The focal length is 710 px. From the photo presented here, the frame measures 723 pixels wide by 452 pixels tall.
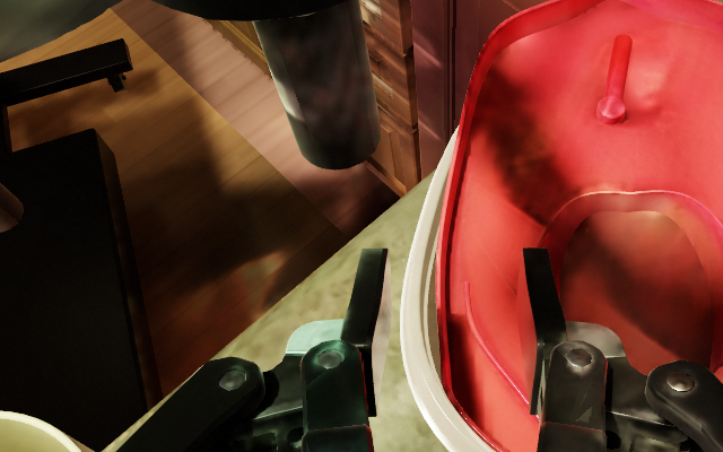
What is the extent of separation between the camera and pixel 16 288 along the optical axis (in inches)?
47.57

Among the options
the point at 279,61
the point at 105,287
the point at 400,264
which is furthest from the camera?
the point at 105,287

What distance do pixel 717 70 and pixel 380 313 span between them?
0.168 meters

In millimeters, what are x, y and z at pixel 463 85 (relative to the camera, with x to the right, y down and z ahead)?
(116, -158, 782)

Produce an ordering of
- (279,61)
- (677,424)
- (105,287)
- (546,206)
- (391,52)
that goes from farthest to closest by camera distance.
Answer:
(105,287) > (391,52) > (546,206) > (677,424) > (279,61)

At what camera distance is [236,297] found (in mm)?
1352

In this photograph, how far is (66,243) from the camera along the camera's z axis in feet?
4.056

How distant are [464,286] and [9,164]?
128.2 centimetres

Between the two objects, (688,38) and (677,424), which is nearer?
(677,424)

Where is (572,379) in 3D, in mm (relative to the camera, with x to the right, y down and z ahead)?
(40, 29, 131)

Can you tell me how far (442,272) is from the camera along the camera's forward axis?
0.732 ft

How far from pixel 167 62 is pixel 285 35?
1648 millimetres

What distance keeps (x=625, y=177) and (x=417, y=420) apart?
0.444ft

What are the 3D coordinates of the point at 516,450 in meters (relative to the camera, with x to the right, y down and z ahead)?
(0.044, 0.064, 0.199)

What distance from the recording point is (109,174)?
1330 millimetres

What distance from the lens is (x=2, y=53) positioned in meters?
0.571

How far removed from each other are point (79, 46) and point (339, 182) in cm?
72.4

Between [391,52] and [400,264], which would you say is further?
[391,52]

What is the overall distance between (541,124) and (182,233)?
1.253 m

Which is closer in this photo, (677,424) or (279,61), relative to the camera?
(279,61)

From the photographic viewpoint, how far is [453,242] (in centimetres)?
23.4

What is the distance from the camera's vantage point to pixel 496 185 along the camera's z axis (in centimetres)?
24.0

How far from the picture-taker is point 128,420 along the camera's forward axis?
1.086m
